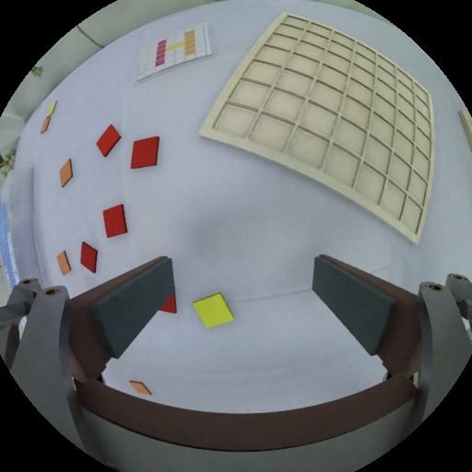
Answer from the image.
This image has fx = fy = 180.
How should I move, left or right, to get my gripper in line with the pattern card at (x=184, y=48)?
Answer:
Left, no doubt.
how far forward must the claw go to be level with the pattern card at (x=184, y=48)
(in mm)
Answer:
About 28 mm.
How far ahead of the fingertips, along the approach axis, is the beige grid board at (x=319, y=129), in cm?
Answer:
1.9 cm.
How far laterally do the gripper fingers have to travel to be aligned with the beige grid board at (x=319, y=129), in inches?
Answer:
2.3 in to the right to line up with the beige grid board at (x=319, y=129).
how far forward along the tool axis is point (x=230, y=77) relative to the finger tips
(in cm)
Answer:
2.2 cm more.
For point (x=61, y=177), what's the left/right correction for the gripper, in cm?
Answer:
That's 21.8 cm to the left.
